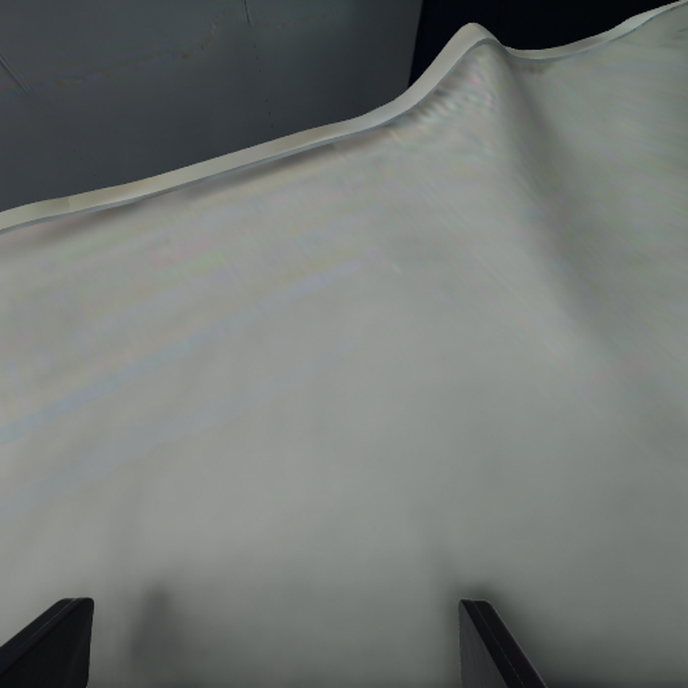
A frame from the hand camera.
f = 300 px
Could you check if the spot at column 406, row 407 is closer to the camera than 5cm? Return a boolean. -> False
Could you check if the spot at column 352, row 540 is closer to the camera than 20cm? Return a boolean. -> True
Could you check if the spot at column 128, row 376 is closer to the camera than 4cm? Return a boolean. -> False
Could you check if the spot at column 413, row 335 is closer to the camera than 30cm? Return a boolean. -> True
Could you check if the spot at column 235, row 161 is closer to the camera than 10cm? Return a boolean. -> False
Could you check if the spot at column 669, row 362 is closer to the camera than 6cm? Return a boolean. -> False
